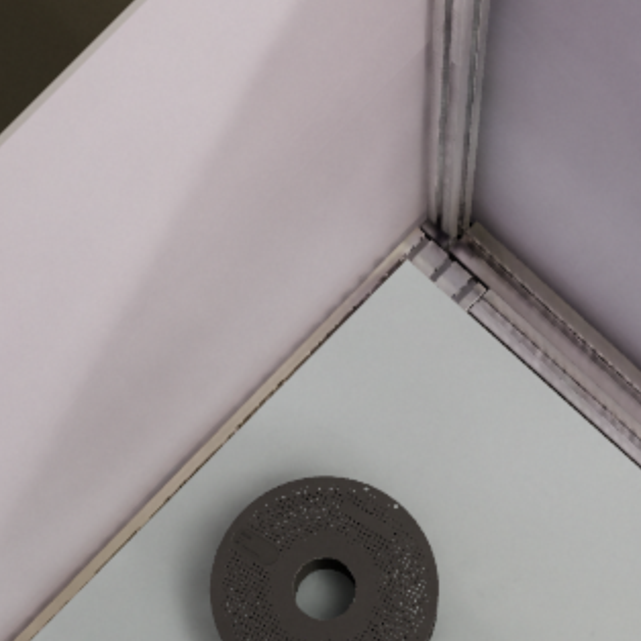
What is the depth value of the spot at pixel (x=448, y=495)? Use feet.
Approx. 7.6 feet
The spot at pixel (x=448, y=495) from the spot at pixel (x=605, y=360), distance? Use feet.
Approx. 0.7 feet
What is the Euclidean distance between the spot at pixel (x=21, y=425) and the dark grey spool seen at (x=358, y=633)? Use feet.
Approx. 1.8 feet
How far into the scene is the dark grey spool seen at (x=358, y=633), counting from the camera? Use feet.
Approx. 7.5 feet
